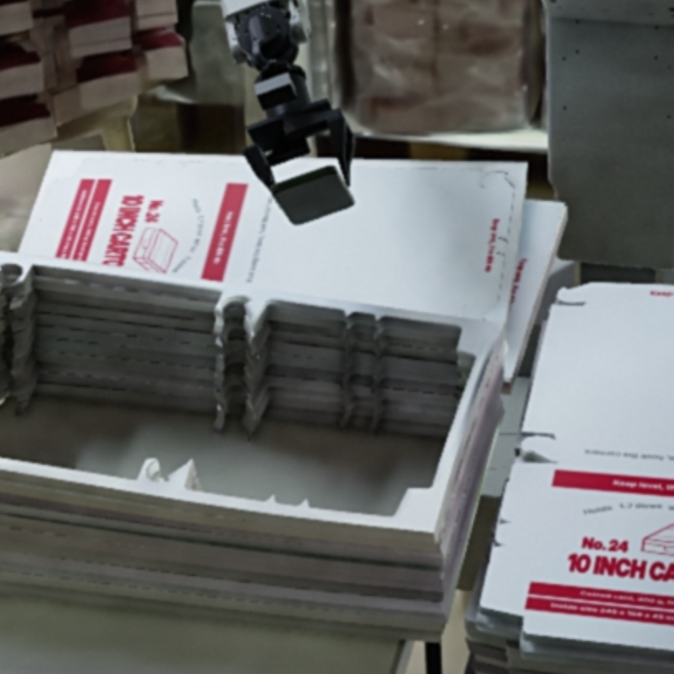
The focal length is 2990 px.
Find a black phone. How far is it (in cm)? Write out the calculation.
Position in the image: (304, 198)
Opposite edges: (279, 207), (345, 184)
Size in the image = √((345 − 279)² + (207 − 184)²) = 70 px
True size ≈ 8.1 cm
Distance = focal length × true size ÷ size in the image = 2990 × 8.1 ÷ 70 = 346.0 cm
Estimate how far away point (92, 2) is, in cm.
466.1
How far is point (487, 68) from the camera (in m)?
5.119
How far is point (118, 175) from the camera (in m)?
4.047
